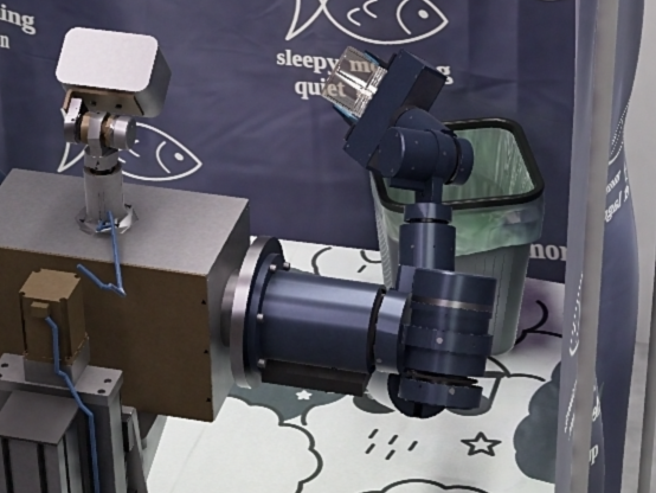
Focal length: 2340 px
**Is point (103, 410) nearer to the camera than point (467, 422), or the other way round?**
Point (103, 410).

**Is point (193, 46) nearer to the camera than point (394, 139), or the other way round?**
Point (394, 139).

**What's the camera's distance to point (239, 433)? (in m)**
3.22 m.

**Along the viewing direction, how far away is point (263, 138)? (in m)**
3.55 m.

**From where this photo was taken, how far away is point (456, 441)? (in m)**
3.20 m.

